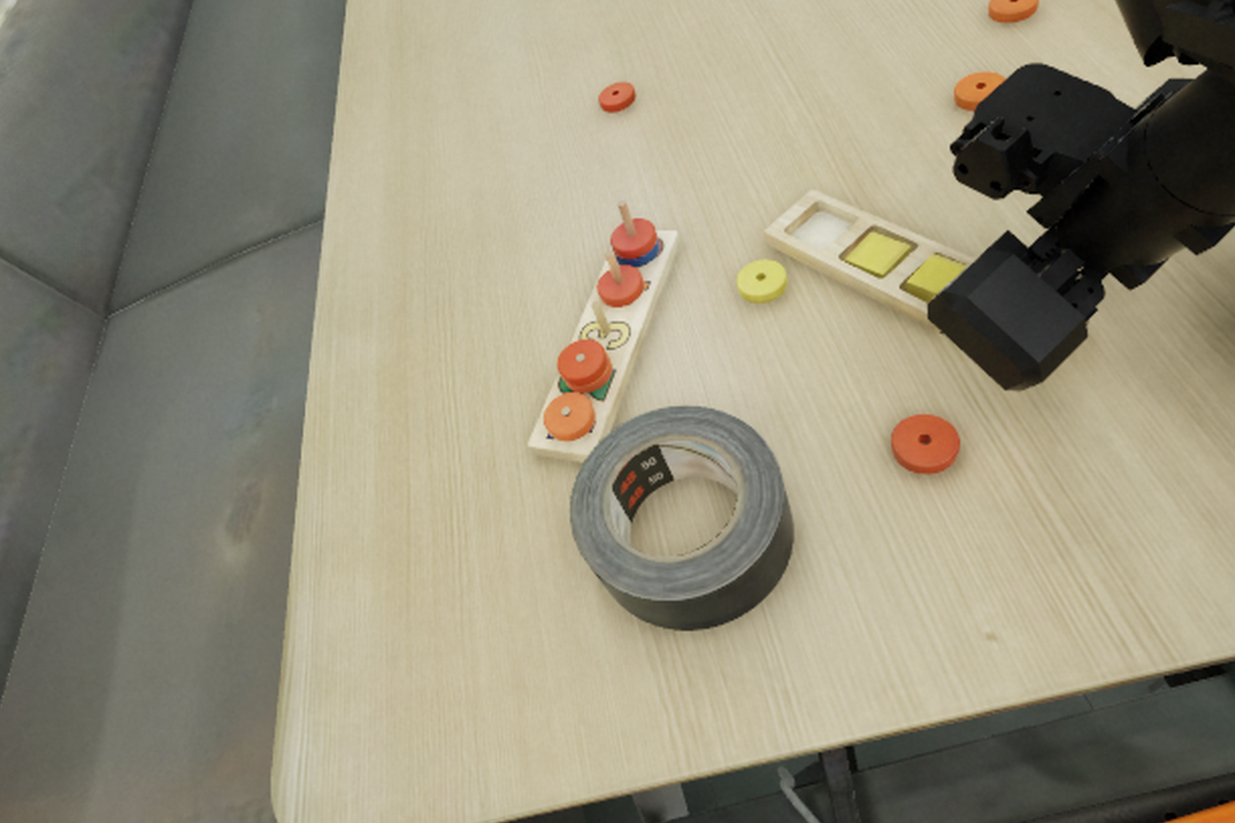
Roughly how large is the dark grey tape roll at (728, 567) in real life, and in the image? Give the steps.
Actual size ≈ 13.3 cm
Opposite edges: (634, 418), (734, 618)
Size in pixels = √((734 - 634)² + (618 - 418)²) = 224 px
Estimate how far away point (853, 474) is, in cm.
48.2
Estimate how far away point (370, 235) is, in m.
0.81
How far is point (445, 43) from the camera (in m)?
1.00
